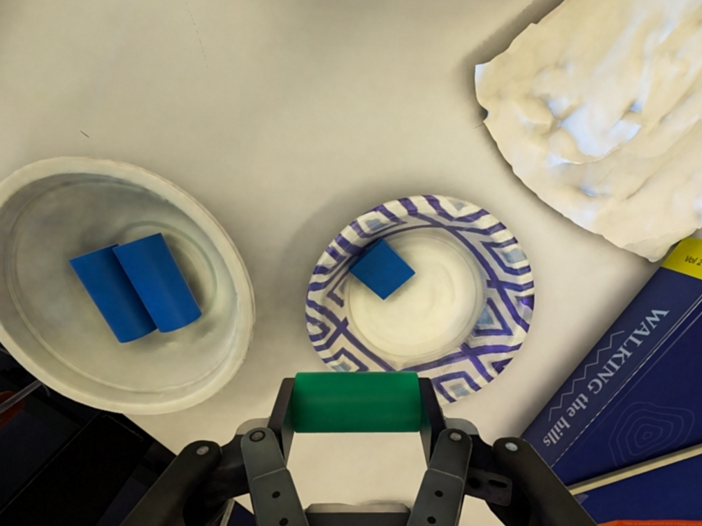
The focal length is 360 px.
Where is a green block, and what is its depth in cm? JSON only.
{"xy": [400, 396], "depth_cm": 16.5}
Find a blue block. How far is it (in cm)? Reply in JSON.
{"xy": [176, 307], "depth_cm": 23.3}
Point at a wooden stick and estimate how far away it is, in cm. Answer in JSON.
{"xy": [617, 475], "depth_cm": 27.7}
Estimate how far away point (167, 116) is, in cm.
22.1
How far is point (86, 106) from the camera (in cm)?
21.8
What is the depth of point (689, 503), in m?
0.30
